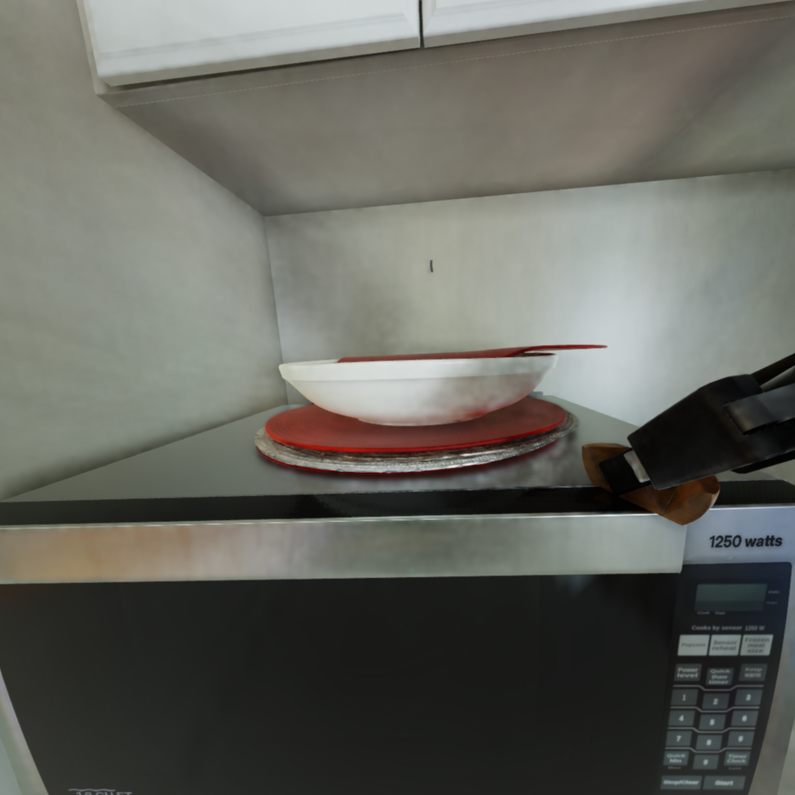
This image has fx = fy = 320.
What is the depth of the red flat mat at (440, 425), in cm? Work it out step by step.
Physical span ≈ 30.9 cm
Edges: (265, 431), (564, 421)
Span in pixels = √((564 − 265)² + (431 − 421)²) = 299 px
Distance = focal length × physical span / span in pixels = 320 × 30.9 / 299 = 33.1 cm
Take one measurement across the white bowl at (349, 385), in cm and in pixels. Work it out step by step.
Physical span ≈ 23.4 cm
Edges: (303, 395), (536, 386)
Span in pixels = √((536 − 303)² + (395 − 386)²) = 233 px
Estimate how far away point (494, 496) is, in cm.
20.3
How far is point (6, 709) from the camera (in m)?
0.22
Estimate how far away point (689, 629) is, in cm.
20.0
